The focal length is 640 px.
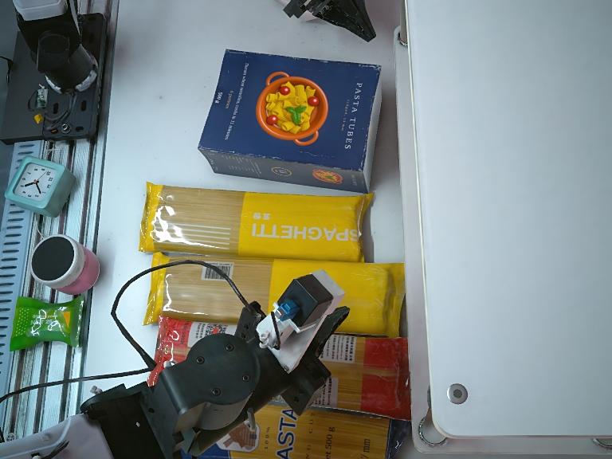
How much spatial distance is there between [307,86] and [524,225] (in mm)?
439

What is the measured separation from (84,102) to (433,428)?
2.108 feet

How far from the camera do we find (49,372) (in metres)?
0.752

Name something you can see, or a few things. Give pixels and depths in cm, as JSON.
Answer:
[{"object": "yellow pasta bag", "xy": [315, 225], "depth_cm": 74.3}, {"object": "green snack bag", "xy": [62, 321], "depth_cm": 75.2}, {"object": "light teal alarm clock", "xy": [53, 180], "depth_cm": 80.8}, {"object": "blue pasta box", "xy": [279, 126], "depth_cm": 74.9}]

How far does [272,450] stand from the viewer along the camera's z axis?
2.166 feet

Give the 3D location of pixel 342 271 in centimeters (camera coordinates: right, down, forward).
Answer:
(4.1, 4.7, 71.9)

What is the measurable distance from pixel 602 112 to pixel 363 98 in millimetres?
375

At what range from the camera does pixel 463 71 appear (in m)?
0.423

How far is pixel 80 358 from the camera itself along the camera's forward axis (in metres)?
0.753

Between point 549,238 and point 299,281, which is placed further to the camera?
point 299,281

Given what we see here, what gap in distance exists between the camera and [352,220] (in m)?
0.742

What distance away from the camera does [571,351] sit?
350 mm

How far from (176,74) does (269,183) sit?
0.220 m

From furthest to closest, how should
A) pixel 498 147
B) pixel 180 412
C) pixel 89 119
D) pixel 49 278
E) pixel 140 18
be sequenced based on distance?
pixel 140 18
pixel 89 119
pixel 49 278
pixel 180 412
pixel 498 147

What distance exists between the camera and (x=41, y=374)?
0.753 m

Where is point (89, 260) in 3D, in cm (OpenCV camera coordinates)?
(-25.8, 3.7, 76.0)

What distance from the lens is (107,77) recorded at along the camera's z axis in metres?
0.898

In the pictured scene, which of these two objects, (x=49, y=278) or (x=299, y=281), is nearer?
(x=299, y=281)
